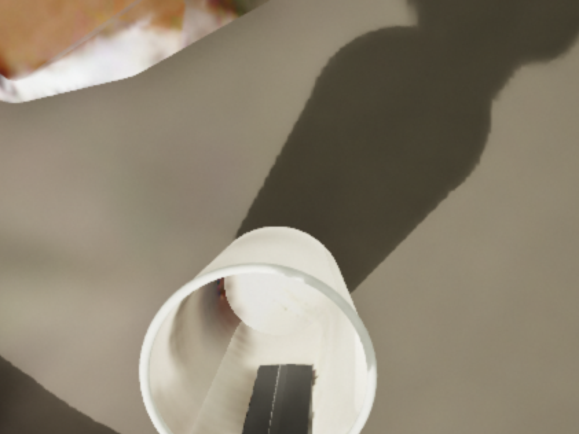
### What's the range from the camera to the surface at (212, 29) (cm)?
about 19.5 centimeters

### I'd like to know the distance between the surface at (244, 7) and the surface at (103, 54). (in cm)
about 3.8 centimeters

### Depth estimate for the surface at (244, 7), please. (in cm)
about 19.3 centimeters

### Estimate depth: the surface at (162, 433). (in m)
about 0.170 meters

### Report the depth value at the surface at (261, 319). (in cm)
about 23.3 centimeters

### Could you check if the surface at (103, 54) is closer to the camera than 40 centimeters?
yes

